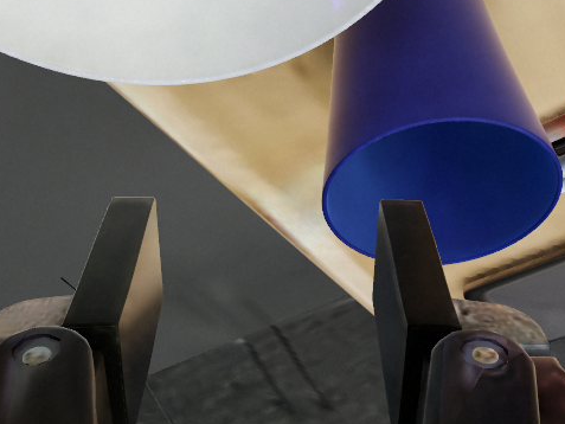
Next, the distance between the red marker located at (560, 122) and the point at (477, 348). [millimeters] Number only. 299
In terms of depth, which comes first from the camera: the point at (477, 348) or the point at (296, 159)? point at (477, 348)
Can you see whether the red marker located at (560, 122) or the point at (218, 46) is farther from the camera? red marker located at (560, 122)
Judging from the image, how far is the point at (296, 159) from the point at (358, 274)? [millimeters] Number only. 116
Taking depth into account, what's the distance between the point at (525, 37) and the point at (449, 353)? [millimeters] Number only. 273
What's the camera depth reading for the point at (525, 37)? [millimeters] Number only. 330
